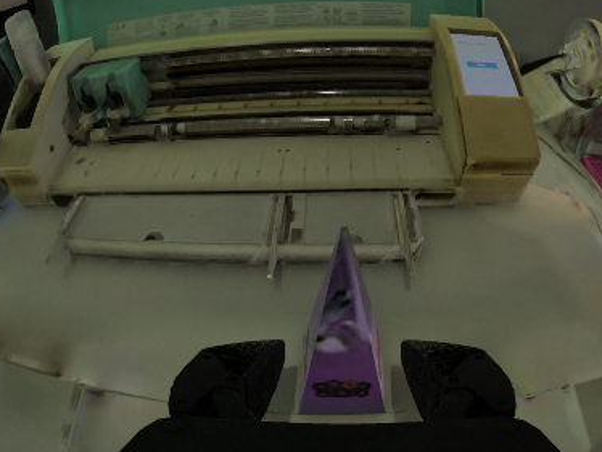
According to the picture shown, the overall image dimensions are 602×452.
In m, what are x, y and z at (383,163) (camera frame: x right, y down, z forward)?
(0.076, -0.057, 0.347)

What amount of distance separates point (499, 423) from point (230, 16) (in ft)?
1.586

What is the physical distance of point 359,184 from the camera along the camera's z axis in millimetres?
334

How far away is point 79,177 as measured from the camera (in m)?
0.372

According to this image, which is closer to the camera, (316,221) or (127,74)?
(316,221)

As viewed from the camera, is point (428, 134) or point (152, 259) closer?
point (152, 259)

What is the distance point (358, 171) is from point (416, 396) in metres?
0.226

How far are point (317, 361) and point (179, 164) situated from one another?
9.95 inches

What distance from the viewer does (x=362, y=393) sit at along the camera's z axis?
21.5 centimetres

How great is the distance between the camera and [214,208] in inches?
13.20

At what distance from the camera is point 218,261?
0.324 meters

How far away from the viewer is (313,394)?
21.8 centimetres

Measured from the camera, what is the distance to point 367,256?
12.09 inches

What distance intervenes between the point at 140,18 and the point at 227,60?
6.49 inches

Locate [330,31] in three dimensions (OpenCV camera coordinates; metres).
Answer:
(0.029, -0.211, 0.385)

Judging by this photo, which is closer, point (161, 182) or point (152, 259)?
point (152, 259)

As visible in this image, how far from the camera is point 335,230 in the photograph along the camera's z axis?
0.308m

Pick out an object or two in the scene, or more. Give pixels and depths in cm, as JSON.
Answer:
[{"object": "paper pyramid", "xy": [329, 367], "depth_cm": 19.8}, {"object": "cream cutting machine", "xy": [251, 71], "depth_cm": 41.4}, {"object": "clear tape dispenser", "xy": [601, 127], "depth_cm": 34.3}]
